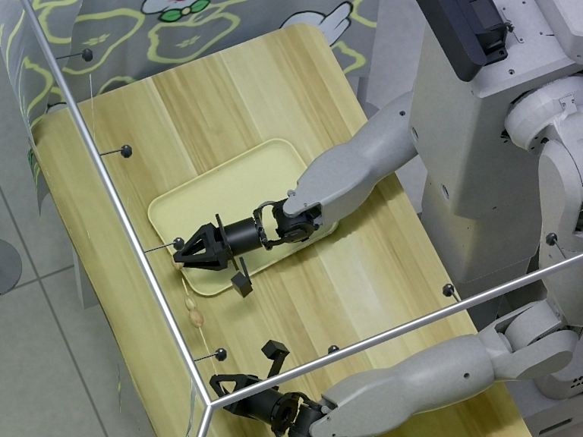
Question: I want to know how far the point at (152, 153) is from the camera. (Unit: m) Leave out the unit.
Answer: 3.99

Question: Guess how far the point at (439, 180) is from the lens. (Unit: m) Leave out the unit.
Answer: 3.63

Question: What depth does the camera see the point at (321, 51) at in m? Leave out the unit.
Answer: 4.09

Question: Need depth of the point at (563, 243) from the camera. (Unit: m) Leave out the unit.
Answer: 3.42

Question: Say the depth of the point at (531, 224). (Unit: m) Leave out the unit.
Answer: 3.84

Question: What's the z-distance of the point at (415, 287) from the camera in m? Leave out the unit.
Answer: 3.89

Question: does the point at (248, 227) exceed 1.7 meters in distance from the camera
Answer: Yes.

Question: The point at (415, 287) is how far from the point at (152, 153) in m? Leave out the unit.
Answer: 0.55

